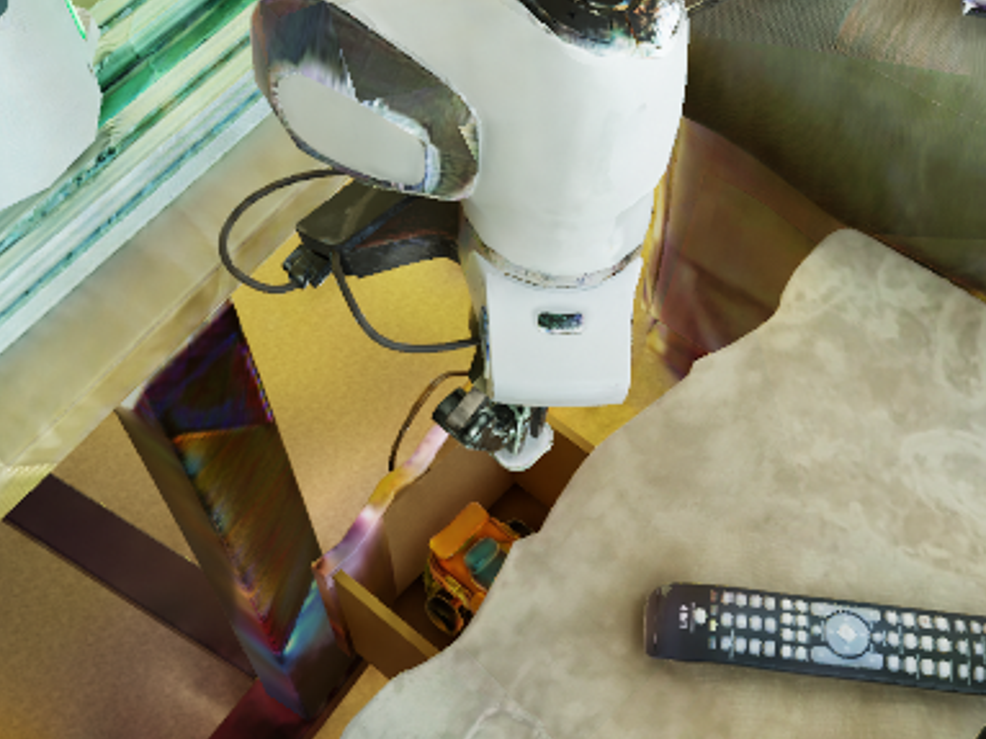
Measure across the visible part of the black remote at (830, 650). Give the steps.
Real size ~ 4.7 cm
Opposite edges: (827, 679), (836, 600)
Apparent size = sqrt((836 - 827)**2 + (679 - 600)**2) = 80 px
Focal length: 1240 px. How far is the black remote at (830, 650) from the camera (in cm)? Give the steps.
Distance = focal length * real size / apparent size = 1240 * 4.7 / 80 = 72.8 cm
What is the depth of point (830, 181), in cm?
91.5
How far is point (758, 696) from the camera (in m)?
0.710
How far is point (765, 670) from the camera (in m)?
0.701
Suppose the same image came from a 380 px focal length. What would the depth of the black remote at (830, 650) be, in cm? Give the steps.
Distance = focal length * real size / apparent size = 380 * 4.7 / 80 = 22.3 cm
